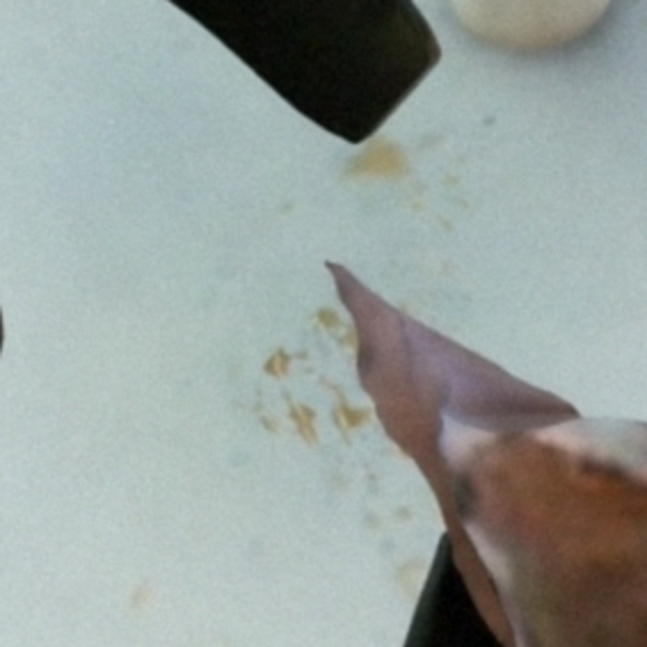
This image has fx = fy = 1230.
Q: Estimate the distance from the camera to pixel (369, 69). (Unit: mm)
A: Relative to the camera, pixel (369, 69) sits at a depth of 191 mm.
Q: Depth order question: does pixel (355, 572) come after pixel (520, 99) going away from the camera? Yes or no?
A: no
Q: Can you tell me which is farther away, pixel (460, 131) or pixel (446, 433)?
A: Of pixel (460, 131) and pixel (446, 433), the more distant from the viewpoint is pixel (460, 131).
Q: Next, the distance between pixel (355, 572) and pixel (446, 433). (Unit: mm)
A: The direct distance between pixel (355, 572) and pixel (446, 433) works out to 201 mm.
Q: How far is pixel (284, 558) from me, looking through this camera? (Unit: mm)
A: Measured from the camera, pixel (284, 558) is 338 mm away.
Q: How far is pixel (106, 396) from where the picture was taken? (Unit: mm)
A: Seen from the camera, pixel (106, 396) lies at a depth of 361 mm.
